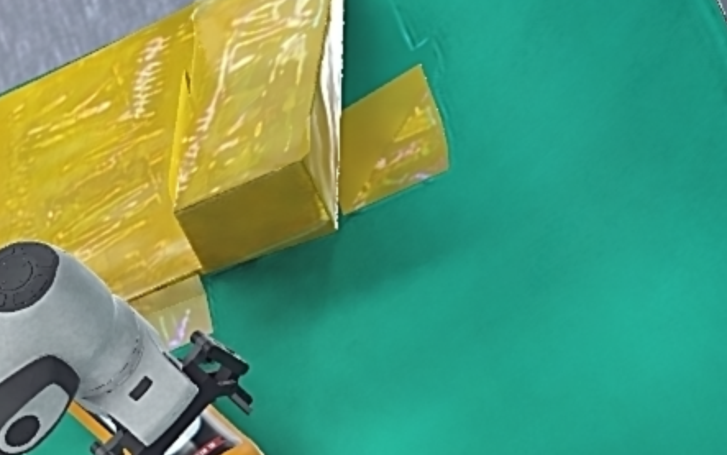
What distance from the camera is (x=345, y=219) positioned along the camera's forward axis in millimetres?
4689

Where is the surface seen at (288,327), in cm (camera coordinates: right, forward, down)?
(-6.6, 464.6, 8.8)

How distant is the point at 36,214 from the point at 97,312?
549mm

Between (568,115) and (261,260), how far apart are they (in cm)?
30.1

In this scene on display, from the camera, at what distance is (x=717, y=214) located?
4563 millimetres

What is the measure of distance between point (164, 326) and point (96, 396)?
1.261 feet

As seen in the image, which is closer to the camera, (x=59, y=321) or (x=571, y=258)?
(x=59, y=321)

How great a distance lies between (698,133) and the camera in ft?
15.142

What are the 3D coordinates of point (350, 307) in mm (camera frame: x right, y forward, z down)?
(-12, 4636, 70)

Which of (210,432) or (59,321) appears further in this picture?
(210,432)

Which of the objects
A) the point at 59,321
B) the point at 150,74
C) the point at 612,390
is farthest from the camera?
the point at 150,74

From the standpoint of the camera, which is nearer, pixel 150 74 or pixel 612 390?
pixel 612 390

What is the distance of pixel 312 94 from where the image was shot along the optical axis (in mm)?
4665

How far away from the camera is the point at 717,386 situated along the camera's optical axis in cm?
446.9

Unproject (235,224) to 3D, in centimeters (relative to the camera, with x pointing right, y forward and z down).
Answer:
(-11.2, 464.3, -0.3)

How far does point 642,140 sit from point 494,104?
0.495 ft

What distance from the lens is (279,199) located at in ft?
15.189

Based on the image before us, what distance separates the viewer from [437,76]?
4.741 m

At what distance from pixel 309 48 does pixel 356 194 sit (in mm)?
139

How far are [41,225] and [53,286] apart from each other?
573 mm

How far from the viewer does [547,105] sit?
468.4 cm

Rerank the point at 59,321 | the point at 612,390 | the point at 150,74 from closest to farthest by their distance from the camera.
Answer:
the point at 59,321 → the point at 612,390 → the point at 150,74

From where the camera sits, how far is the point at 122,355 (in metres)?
4.294
